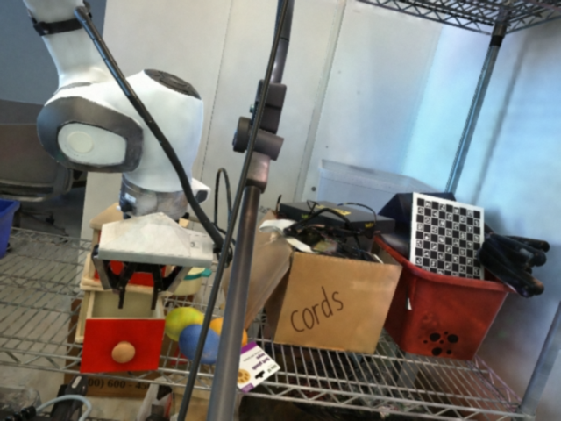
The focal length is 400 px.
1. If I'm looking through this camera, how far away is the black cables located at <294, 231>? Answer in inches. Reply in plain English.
Along the camera's viewing axis, the black cables located at <294, 231> is 32.6 in out.
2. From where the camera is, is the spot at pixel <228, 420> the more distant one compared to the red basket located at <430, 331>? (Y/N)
N
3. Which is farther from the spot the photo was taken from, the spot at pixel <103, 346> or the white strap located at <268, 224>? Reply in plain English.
Checking the spot at pixel <103, 346> against the white strap located at <268, 224>, the farther from the camera turns out to be the white strap located at <268, 224>.
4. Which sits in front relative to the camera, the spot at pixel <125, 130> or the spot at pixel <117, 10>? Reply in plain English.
Of the spot at pixel <125, 130> and the spot at pixel <117, 10>, the one in front from the camera's view is the spot at pixel <125, 130>.
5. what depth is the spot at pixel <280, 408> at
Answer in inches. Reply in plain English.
The depth of the spot at pixel <280, 408> is 41.9 in.
